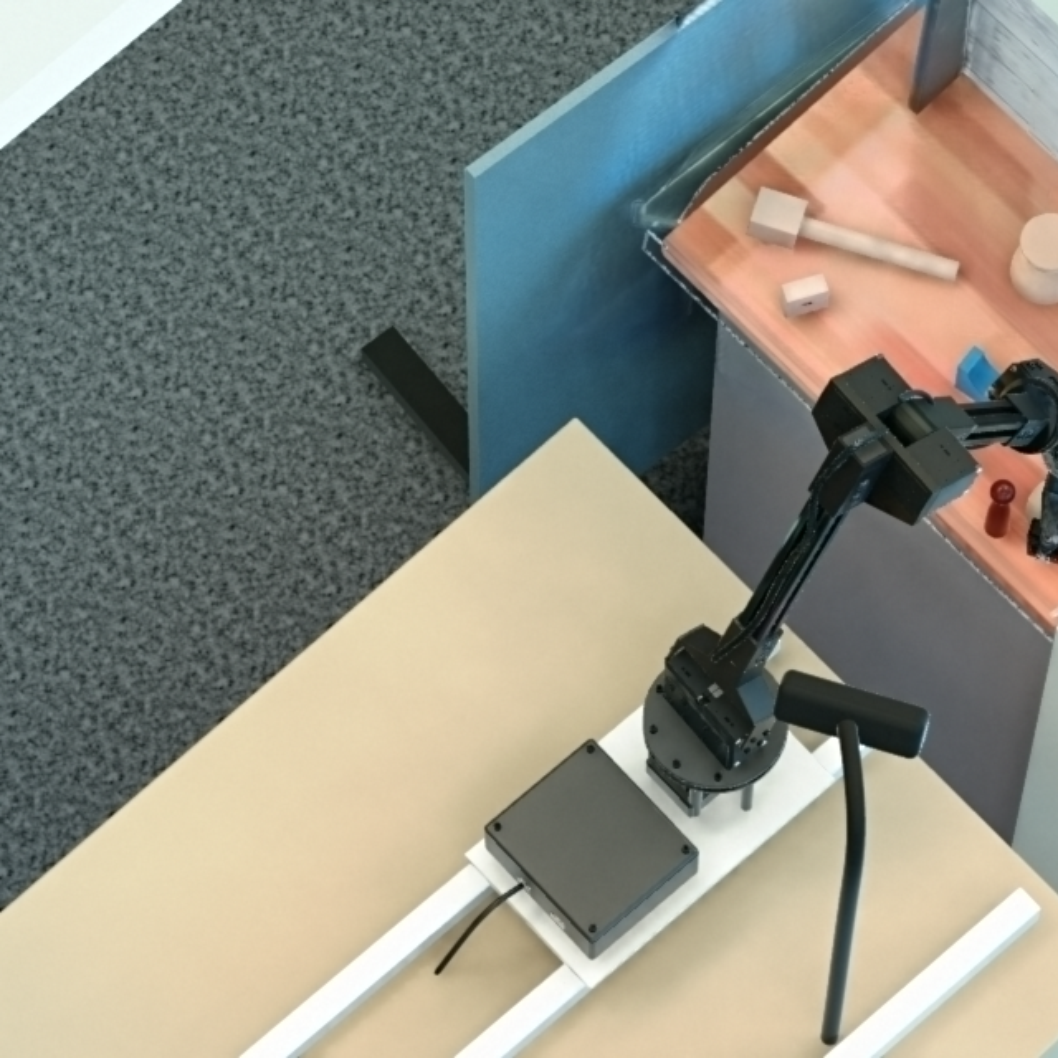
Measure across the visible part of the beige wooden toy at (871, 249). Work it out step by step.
Actual size ≈ 14.2 cm
Edge pixels: (752, 210), (955, 277)
Apparent size = sqrt((955 - 752)^2 + (277 - 210)^2) = 214 px
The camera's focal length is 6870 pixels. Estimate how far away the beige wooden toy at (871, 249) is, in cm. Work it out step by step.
Depth = focal length * actual size / apparent size = 6870 * 14.2 / 214 = 455.9 cm
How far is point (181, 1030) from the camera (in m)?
4.327
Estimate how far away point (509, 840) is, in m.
4.305
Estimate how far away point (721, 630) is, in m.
4.441
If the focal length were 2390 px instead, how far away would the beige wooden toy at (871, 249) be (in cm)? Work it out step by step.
Depth = focal length * actual size / apparent size = 2390 * 14.2 / 214 = 158.6 cm
